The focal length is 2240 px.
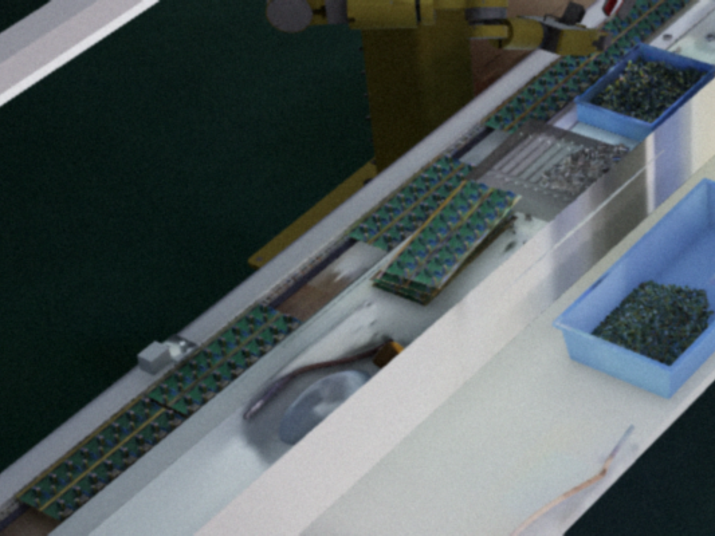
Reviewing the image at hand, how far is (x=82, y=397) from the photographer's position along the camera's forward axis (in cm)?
430.5

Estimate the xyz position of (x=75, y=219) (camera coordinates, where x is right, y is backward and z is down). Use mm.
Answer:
(-601, -4771, -104)

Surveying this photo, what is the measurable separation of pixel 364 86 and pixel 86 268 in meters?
0.836

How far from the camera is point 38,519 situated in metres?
3.000

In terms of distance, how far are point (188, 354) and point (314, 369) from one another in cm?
19.1

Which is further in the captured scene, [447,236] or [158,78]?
[158,78]

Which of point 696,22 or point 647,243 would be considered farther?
point 696,22

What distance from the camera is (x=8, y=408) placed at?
4300mm

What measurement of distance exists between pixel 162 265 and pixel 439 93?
969 millimetres

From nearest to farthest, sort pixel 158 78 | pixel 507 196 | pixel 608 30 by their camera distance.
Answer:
pixel 507 196, pixel 608 30, pixel 158 78

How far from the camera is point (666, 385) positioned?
315.3cm

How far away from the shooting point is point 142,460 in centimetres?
303.1

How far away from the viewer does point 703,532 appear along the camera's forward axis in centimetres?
386.1

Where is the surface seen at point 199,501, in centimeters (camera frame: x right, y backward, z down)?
(-20.9, -295.0, 30.9)

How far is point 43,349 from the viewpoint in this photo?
443.3 cm

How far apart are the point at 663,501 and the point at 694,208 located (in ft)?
2.306

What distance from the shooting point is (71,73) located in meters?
5.235
